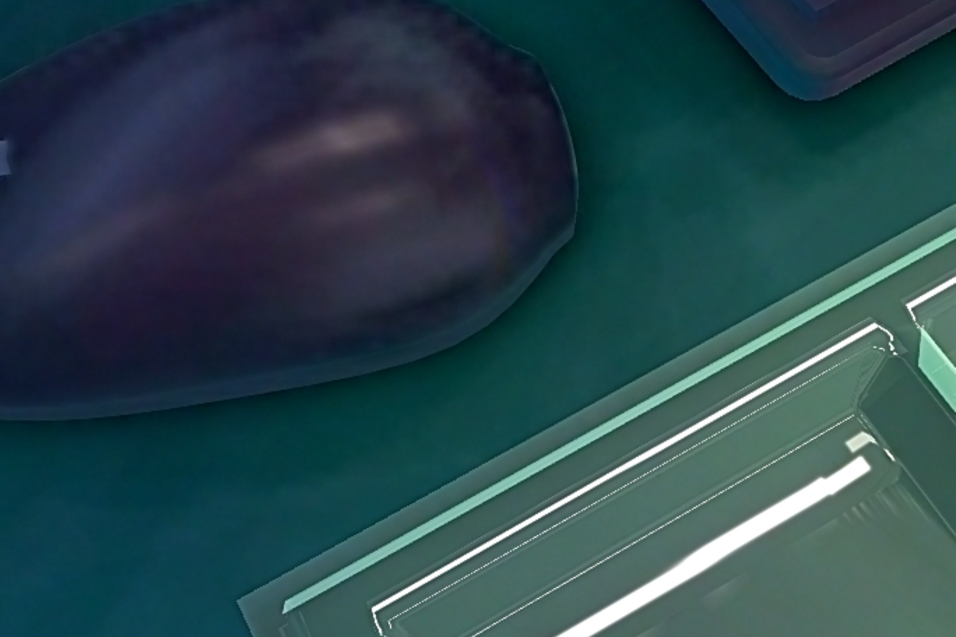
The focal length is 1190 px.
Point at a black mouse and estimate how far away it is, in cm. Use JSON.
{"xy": [196, 168], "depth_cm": 16.4}
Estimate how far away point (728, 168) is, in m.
0.20
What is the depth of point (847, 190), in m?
0.20
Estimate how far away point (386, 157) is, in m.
0.17
